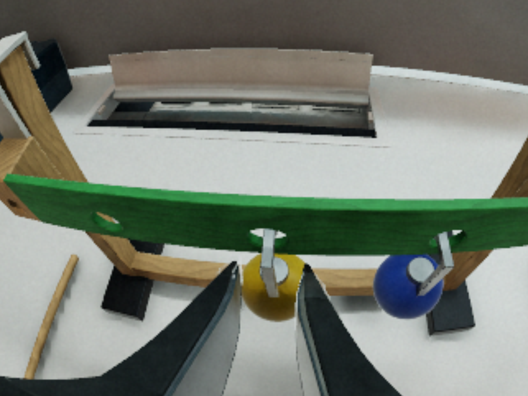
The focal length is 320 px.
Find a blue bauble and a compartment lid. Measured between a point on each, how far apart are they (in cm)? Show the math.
Blue bauble: pixel (421, 281), depth ≈ 11.8 cm
Compartment lid: pixel (170, 68), depth ≈ 39.5 cm
Difference in the image plane ≈ 28.9 cm
Depth difference = 39.5 − 11.8 = 27.7 cm
Distance = √(difference in the image plane² + depth difference²) = √(28.9² + 27.7²) = 40.0 cm
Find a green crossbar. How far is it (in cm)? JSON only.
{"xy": [365, 234], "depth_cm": 9.6}
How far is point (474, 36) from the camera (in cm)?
37.5
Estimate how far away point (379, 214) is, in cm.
8.7
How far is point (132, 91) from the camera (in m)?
0.411
